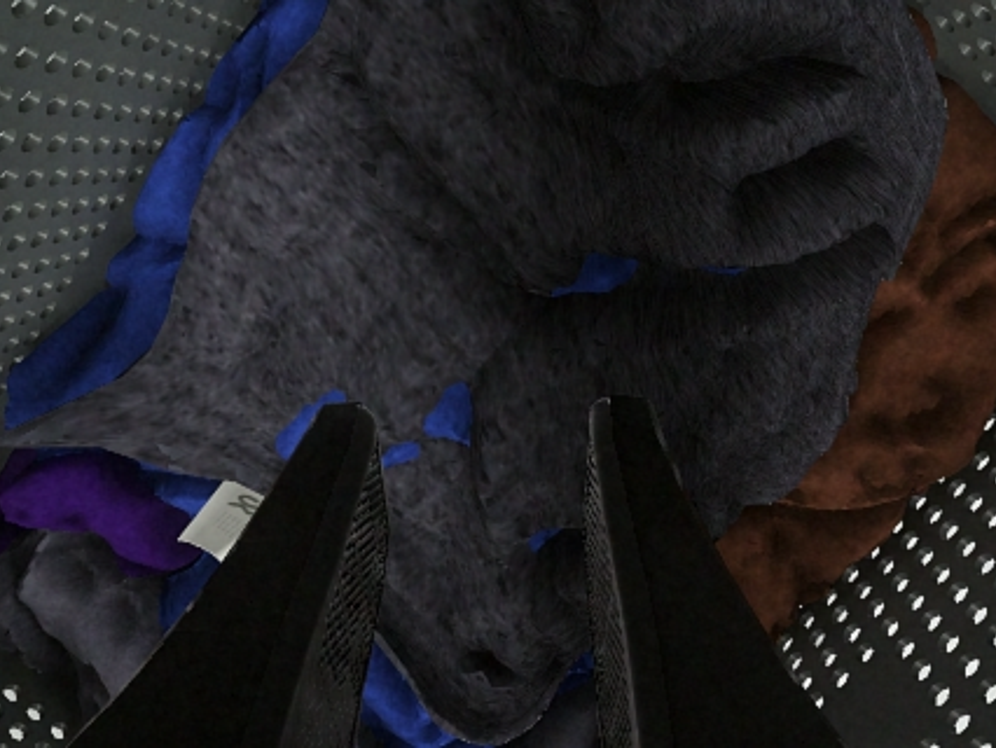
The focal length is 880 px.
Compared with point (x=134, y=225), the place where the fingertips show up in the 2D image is lower.
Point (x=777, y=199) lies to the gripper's right.
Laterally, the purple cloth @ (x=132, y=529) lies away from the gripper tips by 120 millimetres to the left.
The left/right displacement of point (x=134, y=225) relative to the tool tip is 118 millimetres to the left.
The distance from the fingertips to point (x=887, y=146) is 144 millimetres.
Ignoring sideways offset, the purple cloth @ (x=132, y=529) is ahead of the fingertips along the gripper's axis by 91 millimetres.
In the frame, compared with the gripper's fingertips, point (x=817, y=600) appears lower.
